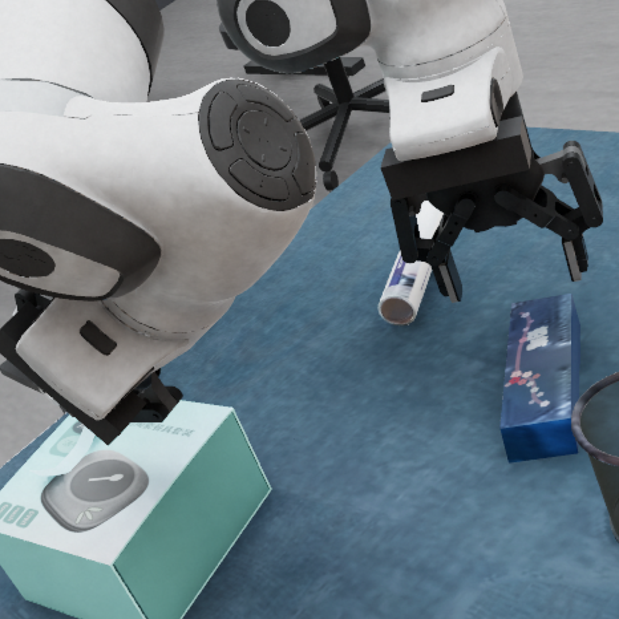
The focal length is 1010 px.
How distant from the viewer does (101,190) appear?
0.46 metres

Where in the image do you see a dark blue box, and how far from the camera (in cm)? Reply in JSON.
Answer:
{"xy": [554, 336], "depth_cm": 82.6}

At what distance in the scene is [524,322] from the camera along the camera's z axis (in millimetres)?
855

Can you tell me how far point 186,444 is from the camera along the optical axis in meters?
0.78

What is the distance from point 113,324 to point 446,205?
0.946 ft

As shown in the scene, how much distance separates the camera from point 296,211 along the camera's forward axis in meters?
0.48

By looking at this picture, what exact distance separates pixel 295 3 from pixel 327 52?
39mm

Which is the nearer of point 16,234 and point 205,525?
point 16,234

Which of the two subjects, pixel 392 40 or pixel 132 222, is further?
pixel 392 40

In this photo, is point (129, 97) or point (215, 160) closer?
point (215, 160)

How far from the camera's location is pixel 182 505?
29.96 inches

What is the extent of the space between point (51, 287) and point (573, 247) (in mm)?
404

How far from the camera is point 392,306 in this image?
0.99 metres

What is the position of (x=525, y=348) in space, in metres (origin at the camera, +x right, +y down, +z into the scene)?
(0.175, 0.032, 0.827)

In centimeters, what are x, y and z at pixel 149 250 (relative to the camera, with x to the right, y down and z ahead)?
(-7.7, -2.8, 48.4)

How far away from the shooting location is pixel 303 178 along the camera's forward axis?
19.17 inches

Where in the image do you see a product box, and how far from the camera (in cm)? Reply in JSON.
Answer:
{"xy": [154, 538], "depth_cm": 73.8}

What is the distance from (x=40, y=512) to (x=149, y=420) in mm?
160

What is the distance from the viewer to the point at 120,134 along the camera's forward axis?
462mm
